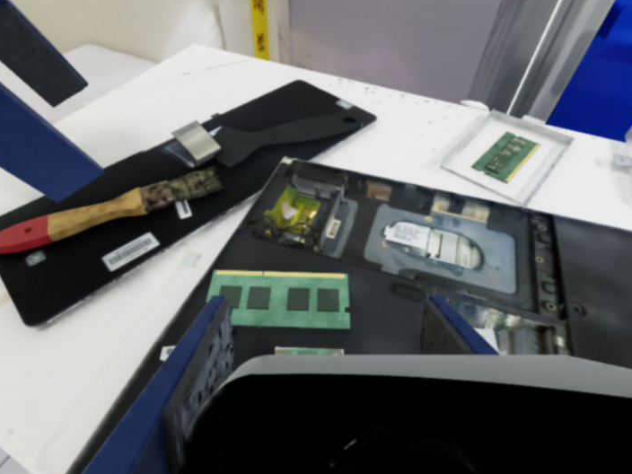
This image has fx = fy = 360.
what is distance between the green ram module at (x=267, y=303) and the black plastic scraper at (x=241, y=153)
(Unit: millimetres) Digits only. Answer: 158
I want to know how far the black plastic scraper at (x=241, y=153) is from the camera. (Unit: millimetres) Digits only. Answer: 280
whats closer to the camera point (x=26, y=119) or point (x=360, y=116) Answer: point (x=26, y=119)
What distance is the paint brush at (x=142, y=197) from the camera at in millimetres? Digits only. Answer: 241
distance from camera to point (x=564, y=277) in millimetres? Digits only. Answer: 177
